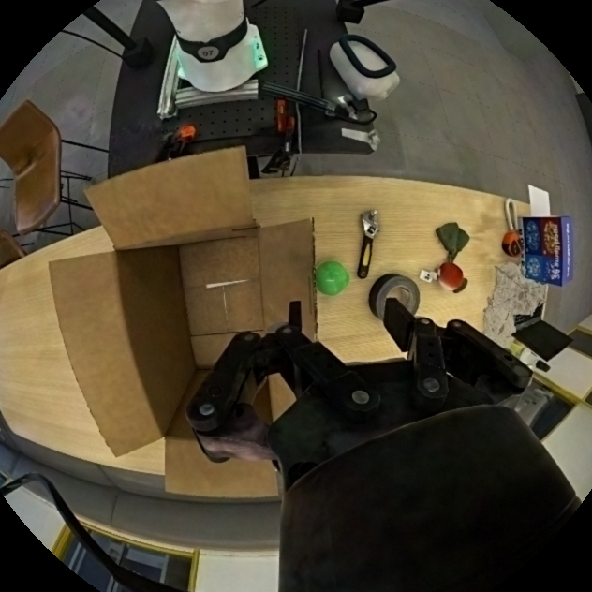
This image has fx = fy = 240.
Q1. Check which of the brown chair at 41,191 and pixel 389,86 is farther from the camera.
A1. the brown chair at 41,191

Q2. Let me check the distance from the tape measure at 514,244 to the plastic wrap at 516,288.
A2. 16 cm

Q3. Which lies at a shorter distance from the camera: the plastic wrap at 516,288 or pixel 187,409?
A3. pixel 187,409

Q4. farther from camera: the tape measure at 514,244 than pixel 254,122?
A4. yes

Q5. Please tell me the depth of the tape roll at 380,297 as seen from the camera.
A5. 55 cm

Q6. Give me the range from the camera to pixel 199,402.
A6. 7 cm

